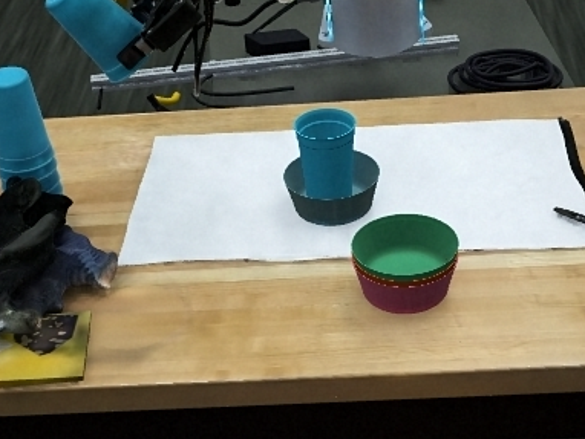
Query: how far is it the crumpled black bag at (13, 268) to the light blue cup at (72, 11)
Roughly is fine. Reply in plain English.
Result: It's about 1 foot.
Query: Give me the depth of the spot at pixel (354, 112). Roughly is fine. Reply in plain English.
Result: The spot at pixel (354, 112) sits about 6 feet away.
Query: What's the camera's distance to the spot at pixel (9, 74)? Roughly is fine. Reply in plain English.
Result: It's 5 feet away.
